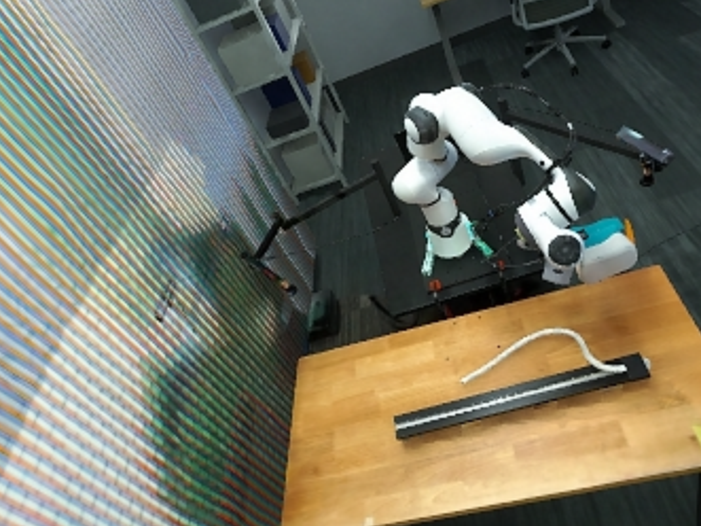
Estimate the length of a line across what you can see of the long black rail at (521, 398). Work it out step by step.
Real span ≈ 67.6 cm
Edges: (396, 431), (650, 365)
Apparent span = sqrt((650 - 396)^2 + (431 - 365)^2) = 262 px
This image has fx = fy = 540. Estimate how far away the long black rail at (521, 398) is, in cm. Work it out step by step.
Depth = focal length * real span / apparent span = 540 * 67.6 / 262 = 139.3 cm
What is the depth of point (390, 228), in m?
2.21
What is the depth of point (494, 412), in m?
1.40
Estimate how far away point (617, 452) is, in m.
1.28
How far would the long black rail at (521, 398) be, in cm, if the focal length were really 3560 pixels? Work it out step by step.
Depth = focal length * real span / apparent span = 3560 * 67.6 / 262 = 918.5 cm
